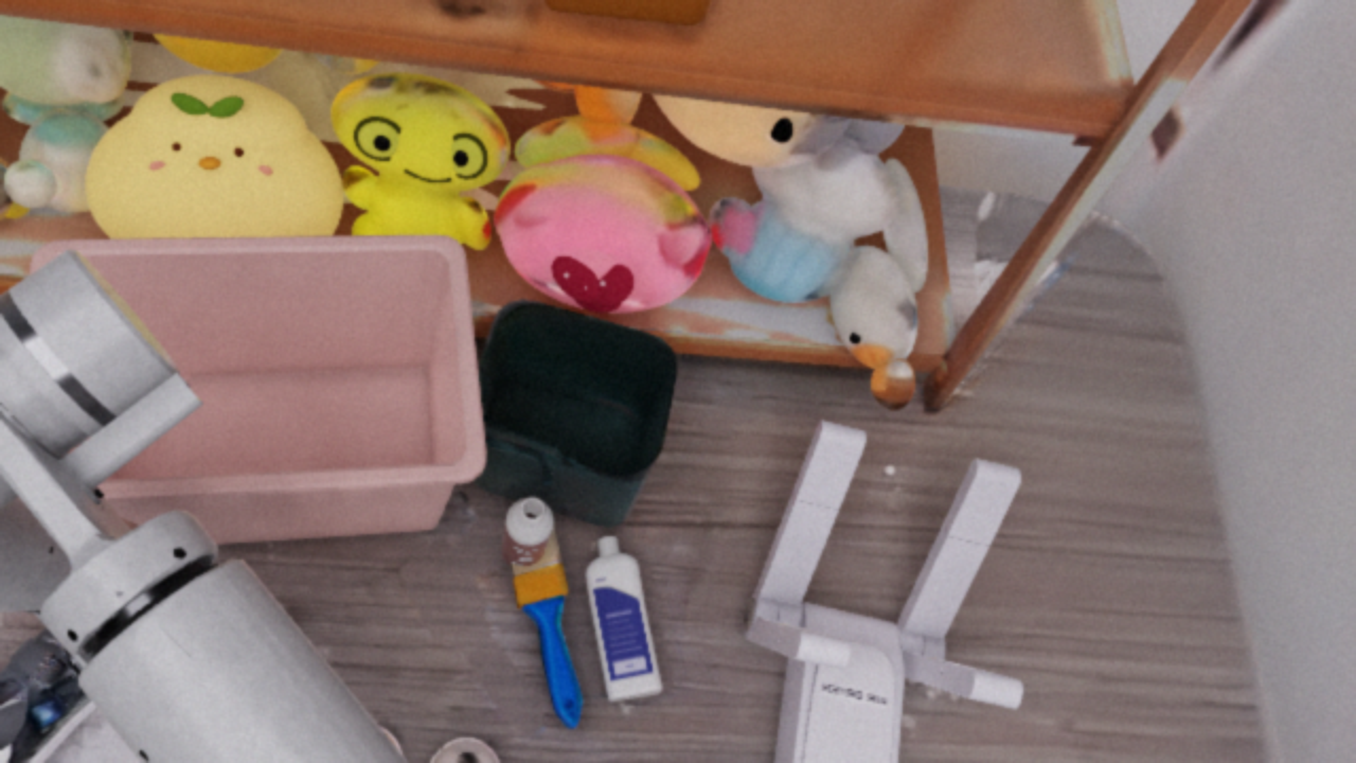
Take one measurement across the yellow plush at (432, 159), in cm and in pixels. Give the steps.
Real span ≈ 13.5 cm
Edge pixels: (347, 149), (504, 168)
Span in the image = sqrt((504 - 347)^2 + (168 - 149)^2) = 158 px
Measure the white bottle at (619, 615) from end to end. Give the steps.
Real span ≈ 12.4 cm
Edge pixels: (608, 555), (636, 697)
Span in the image = sqrt((636 - 608)^2 + (697 - 555)^2) = 145 px
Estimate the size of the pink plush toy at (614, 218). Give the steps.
Real span ≈ 18.6 cm
Edge pixels: (508, 186), (709, 248)
Span in the image = sqrt((709 - 508)^2 + (248 - 186)^2) = 210 px
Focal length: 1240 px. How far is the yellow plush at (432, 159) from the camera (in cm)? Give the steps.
Distance from the camera = focal length * real span / span in the image = 1240 * 13.5 / 158 = 105.9 cm
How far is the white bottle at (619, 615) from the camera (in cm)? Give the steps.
Distance from the camera = focal length * real span / span in the image = 1240 * 12.4 / 145 = 106.0 cm
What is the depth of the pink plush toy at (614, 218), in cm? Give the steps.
Distance from the camera = focal length * real span / span in the image = 1240 * 18.6 / 210 = 109.8 cm
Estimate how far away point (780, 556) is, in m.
1.054
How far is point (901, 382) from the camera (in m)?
1.152
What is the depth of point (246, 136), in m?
1.005
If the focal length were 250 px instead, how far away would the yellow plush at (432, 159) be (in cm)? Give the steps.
Distance from the camera = focal length * real span / span in the image = 250 * 13.5 / 158 = 21.4 cm
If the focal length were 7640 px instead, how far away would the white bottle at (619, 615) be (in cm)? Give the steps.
Distance from the camera = focal length * real span / span in the image = 7640 * 12.4 / 145 = 653.4 cm
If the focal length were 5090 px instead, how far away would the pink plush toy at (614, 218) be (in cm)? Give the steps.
Distance from the camera = focal length * real span / span in the image = 5090 * 18.6 / 210 = 450.8 cm
